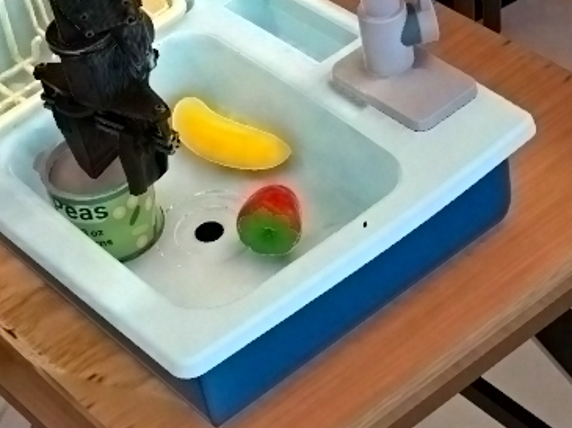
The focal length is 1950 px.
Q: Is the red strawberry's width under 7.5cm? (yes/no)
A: Yes
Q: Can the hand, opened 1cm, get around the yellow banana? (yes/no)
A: No
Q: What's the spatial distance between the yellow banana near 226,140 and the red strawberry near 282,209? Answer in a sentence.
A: It comes to 8.8cm.
